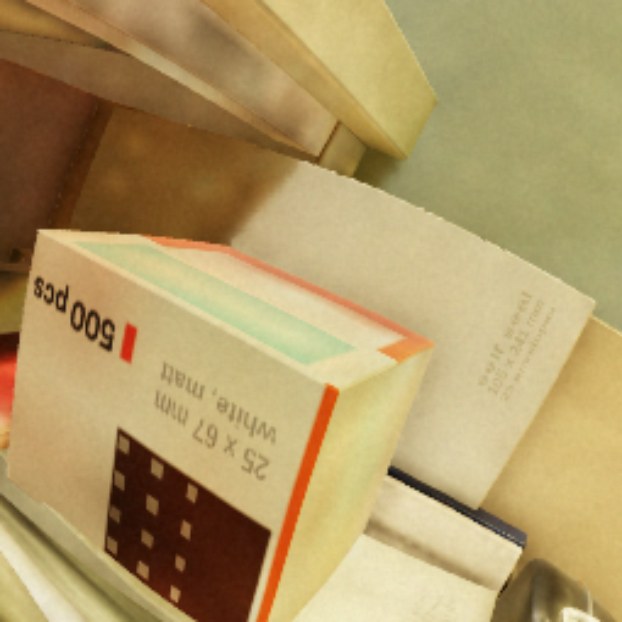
1. Using depth, how far is pixel x=113, y=579 from pixel x=601, y=47?
[A] 16.5 centimetres
[B] 29.9 centimetres
[B]
2. Using depth, how far is pixel x=235, y=145 from pixel x=525, y=269?
[A] 1.7 centimetres
[B] 6.5 centimetres
[C] 13.0 centimetres
[D] 3.3 centimetres
[C]
3. Using depth, how far is pixel x=108, y=259 from pixel x=20, y=220?
[A] 12.2 centimetres
[B] 29.0 centimetres
[C] 18.8 centimetres
[C]
4. How far off is pixel x=113, y=579 from whoever took this picture?
[A] 25.9 centimetres
[B] 12.1 centimetres
[B]
